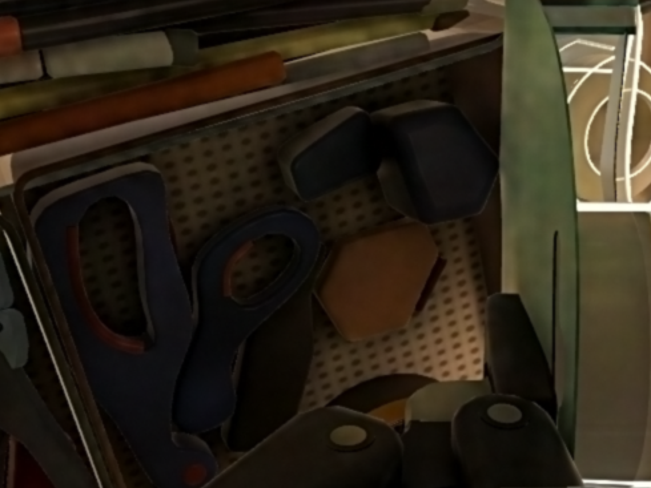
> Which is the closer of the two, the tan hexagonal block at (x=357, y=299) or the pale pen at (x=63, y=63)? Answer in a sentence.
Of the two, the tan hexagonal block at (x=357, y=299) and the pale pen at (x=63, y=63), the one nearest the camera is the pale pen.
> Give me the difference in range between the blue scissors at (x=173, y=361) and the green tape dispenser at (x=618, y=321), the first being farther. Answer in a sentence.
From the camera, the blue scissors at (x=173, y=361) are more distant than the green tape dispenser at (x=618, y=321) by 0.182 m.
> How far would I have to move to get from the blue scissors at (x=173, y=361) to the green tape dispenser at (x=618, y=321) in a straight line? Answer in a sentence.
The distance of the blue scissors at (x=173, y=361) from the green tape dispenser at (x=618, y=321) is about 0.206 m.
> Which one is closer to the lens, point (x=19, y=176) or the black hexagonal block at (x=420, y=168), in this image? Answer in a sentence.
Comparing how far point (x=19, y=176) and the black hexagonal block at (x=420, y=168) are from the camera, the nearer is point (x=19, y=176).
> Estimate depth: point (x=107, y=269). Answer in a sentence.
The camera depth at point (x=107, y=269) is 0.344 m.
